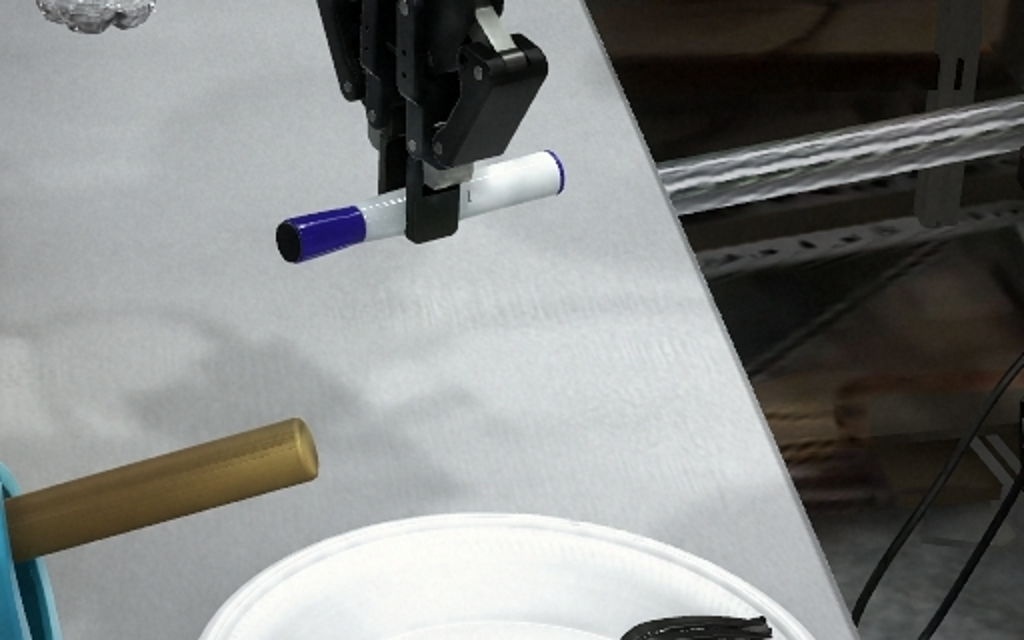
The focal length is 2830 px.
* **the wooden mug tree measured width:** 11 mm.
* **the wooden mug tree maximum length:** 56 mm.
